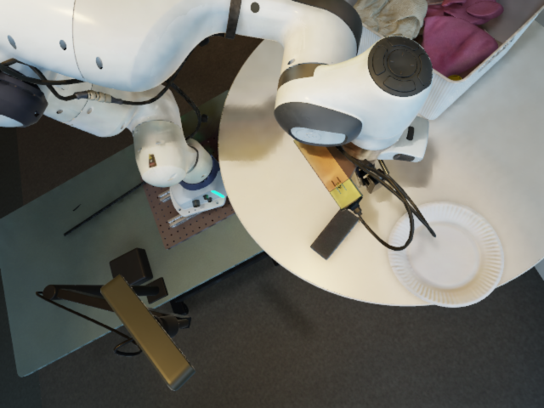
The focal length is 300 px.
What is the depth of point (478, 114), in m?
0.73
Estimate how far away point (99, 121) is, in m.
0.53
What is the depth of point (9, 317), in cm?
109.1
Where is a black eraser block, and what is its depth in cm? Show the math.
Pixel: (340, 224)
Opposite edges: (318, 254), (351, 212)
Size in pixels = sqrt((351 - 318)**2 + (254 - 212)**2) = 53 px
Physical size ~ 12.5 cm
Distance = focal length * physical size / size in pixels = 300 * 12.5 / 53 = 70.8 cm
